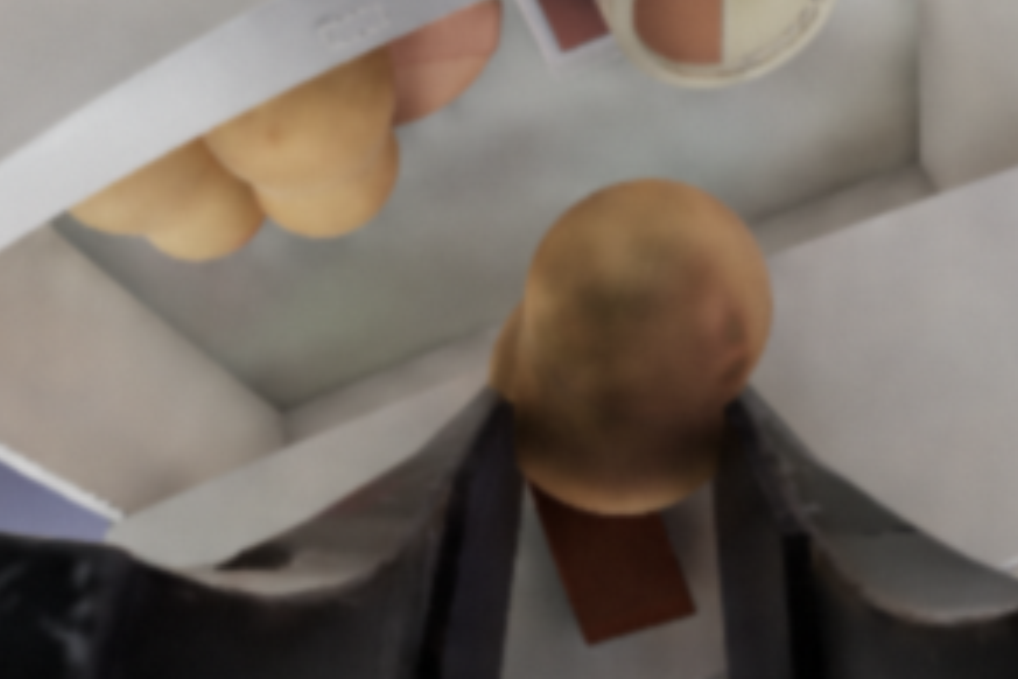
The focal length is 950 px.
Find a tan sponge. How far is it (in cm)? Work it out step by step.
Pixel: (634, 428)
Edge pixels: (521, 301), (745, 390)
Span in the image = √((745 - 521)² + (390 - 301)²) = 241 px
Real span ≈ 3.2 cm
Depth = focal length · real span / span in the image = 950 · 3.2 / 241 = 12.6 cm
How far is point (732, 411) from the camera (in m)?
0.13
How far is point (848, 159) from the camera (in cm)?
28.3
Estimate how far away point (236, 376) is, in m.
0.29
